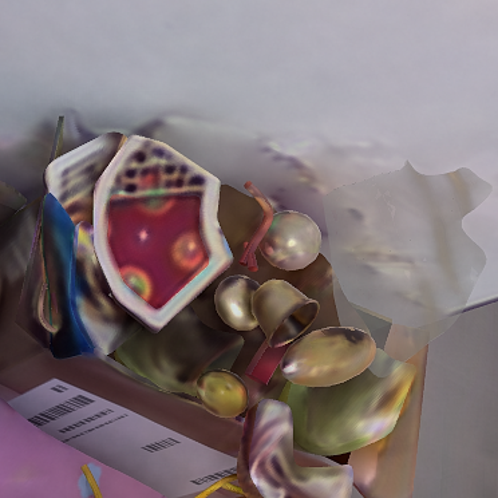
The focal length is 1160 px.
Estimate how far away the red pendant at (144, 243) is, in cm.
54.2
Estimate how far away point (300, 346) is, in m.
0.542
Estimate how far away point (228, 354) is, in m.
0.559
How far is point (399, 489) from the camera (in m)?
0.595
